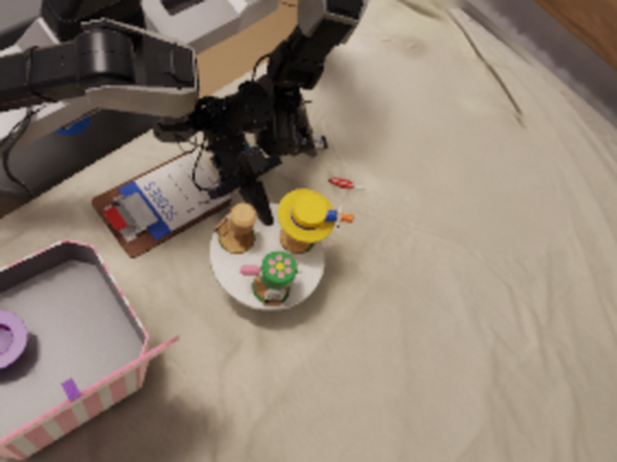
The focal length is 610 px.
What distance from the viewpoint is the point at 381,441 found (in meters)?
0.955

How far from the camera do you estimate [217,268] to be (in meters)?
0.931

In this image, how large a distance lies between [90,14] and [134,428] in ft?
1.972

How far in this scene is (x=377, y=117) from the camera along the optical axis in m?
1.236

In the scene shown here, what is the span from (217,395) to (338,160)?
48.5 cm

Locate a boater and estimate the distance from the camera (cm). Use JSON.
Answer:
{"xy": [303, 209], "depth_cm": 88.5}

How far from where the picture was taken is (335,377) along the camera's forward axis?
3.224 feet

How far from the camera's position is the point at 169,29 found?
108.2 cm

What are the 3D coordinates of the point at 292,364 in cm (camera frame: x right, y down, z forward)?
(-2.3, 20.8, 97.7)

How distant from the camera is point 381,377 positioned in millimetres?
999

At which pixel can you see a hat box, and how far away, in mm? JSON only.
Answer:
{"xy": [64, 355], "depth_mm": 839}

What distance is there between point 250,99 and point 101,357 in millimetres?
406

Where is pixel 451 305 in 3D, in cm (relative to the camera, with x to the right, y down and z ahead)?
(25.8, 13.1, 108.5)

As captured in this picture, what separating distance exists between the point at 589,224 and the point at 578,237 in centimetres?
4.8

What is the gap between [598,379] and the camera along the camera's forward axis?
1.085 m

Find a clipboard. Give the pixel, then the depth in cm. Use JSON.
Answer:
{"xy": [121, 220], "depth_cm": 98.3}

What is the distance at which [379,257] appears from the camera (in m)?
1.095
